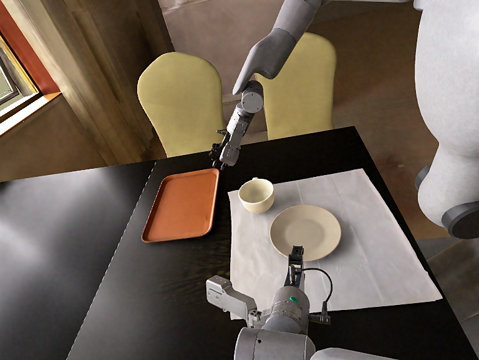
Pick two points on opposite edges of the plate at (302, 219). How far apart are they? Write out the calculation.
True size ~ 17.5 cm
Edge pixels: (270, 225), (340, 239)
Apparent size = sqrt((340 - 270)**2 + (239 - 225)**2) = 71 px
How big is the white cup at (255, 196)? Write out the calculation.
True size ~ 10.2 cm
Edge pixels: (243, 204), (273, 185)
Apparent size = sqrt((273 - 243)**2 + (204 - 185)**2) = 36 px
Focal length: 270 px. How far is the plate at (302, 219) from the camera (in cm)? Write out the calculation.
Distance from the camera = focal length * true size / apparent size = 270 * 17.5 / 71 = 66.5 cm
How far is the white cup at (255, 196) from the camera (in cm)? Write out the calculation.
Distance from the camera = focal length * true size / apparent size = 270 * 10.2 / 36 = 76.5 cm
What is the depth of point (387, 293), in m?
0.56
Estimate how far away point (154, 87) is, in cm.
146.5
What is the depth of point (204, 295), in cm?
64.8
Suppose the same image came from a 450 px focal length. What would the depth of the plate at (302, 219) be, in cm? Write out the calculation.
Distance from the camera = focal length * true size / apparent size = 450 * 17.5 / 71 = 110.9 cm
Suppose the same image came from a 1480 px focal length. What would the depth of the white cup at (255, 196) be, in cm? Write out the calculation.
Distance from the camera = focal length * true size / apparent size = 1480 * 10.2 / 36 = 419.3 cm
